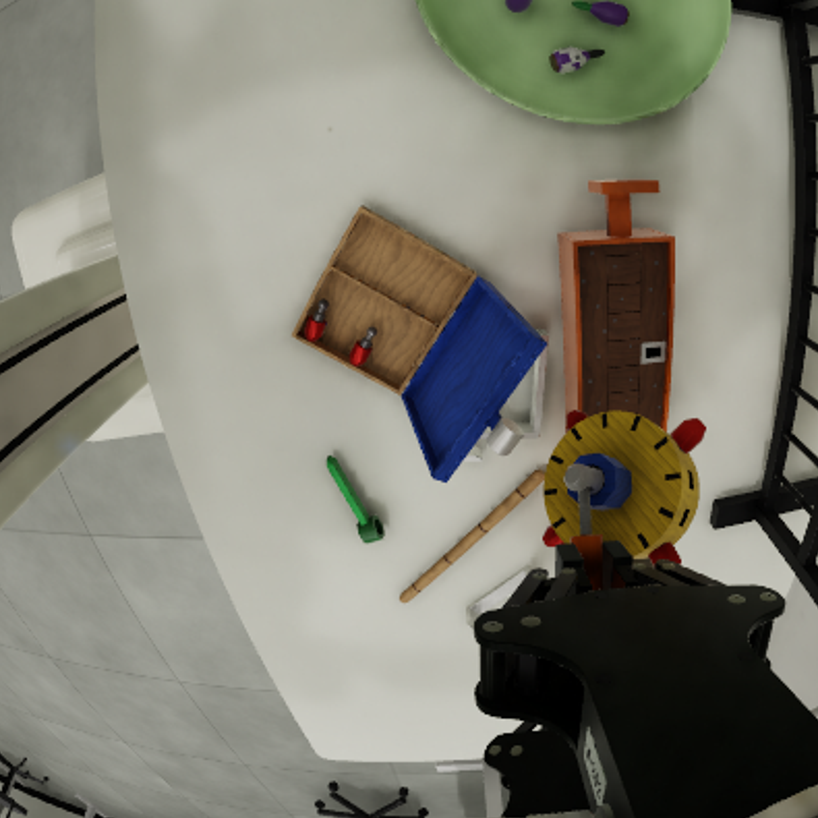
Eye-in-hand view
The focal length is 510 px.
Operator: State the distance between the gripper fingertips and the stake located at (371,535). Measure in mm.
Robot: 231mm.
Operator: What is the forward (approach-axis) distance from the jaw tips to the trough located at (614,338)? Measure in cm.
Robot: 12.5cm.
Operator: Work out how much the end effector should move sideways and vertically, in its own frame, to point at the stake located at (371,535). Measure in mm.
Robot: Left: 120mm; down: 56mm.
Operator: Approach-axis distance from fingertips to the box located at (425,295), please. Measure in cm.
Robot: 14.4cm.
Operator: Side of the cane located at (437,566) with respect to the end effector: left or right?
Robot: Left.
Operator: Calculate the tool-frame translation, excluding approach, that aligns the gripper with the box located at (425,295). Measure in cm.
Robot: Left: 7.3cm; up: 12.0cm.
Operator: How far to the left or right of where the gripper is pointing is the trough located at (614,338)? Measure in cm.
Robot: Right: 4.4cm.
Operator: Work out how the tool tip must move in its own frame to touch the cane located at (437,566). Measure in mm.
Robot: Left: 71mm; down: 93mm; forward: 219mm.
